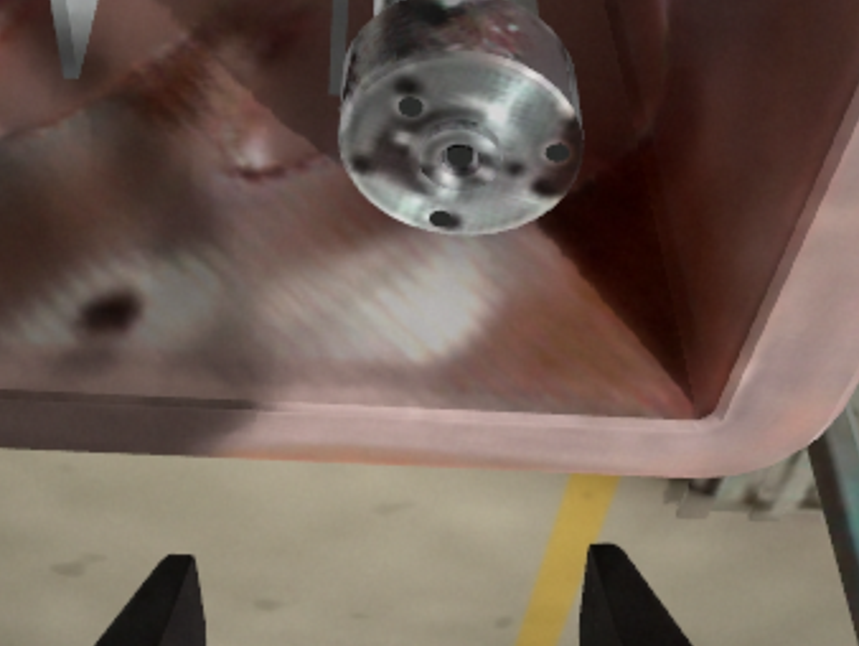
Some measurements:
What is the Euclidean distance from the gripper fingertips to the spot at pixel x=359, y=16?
Around 5.2 inches
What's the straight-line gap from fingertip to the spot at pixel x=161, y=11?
Around 5.4 inches
